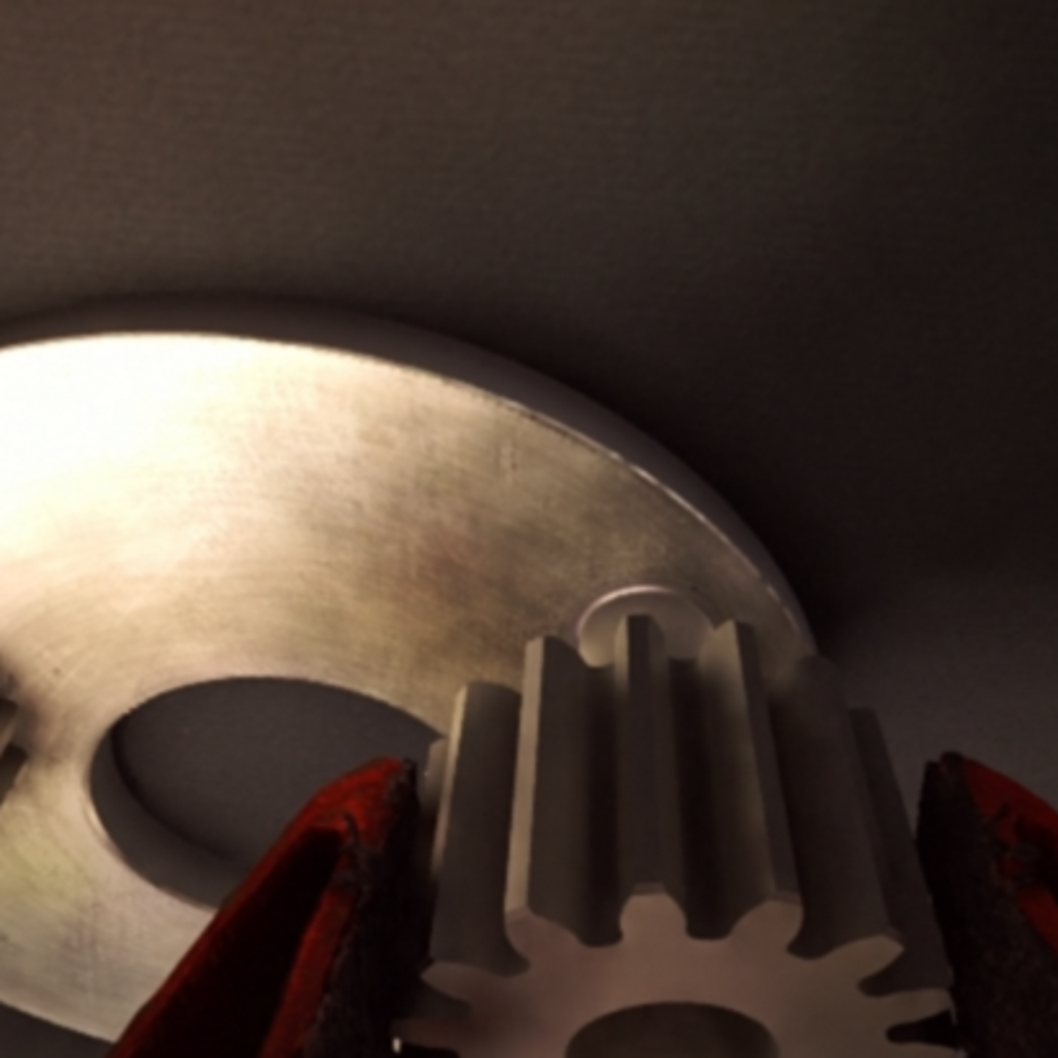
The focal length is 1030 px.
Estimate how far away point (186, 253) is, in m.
0.095
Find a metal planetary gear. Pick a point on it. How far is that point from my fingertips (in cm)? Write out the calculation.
Where the fingertips would meet: pixel (659, 847), depth ≈ 9.5 cm
Metal planetary gear: pixel (686, 886), depth ≈ 6.9 cm
Ahead = object depth − fingertip depth = 6.9 − 9.5 = -2.6 cm
Right of the fingertips ≈ 0.0 cm
Down from the fingertips ≈ -0.6 cm
Straight-line distance = √(ahead² + right² + down²) = √((-2.6)² + 0.0² + (-0.6)²) = 2.7 cm
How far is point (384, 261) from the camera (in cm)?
9.5
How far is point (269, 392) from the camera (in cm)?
9.4
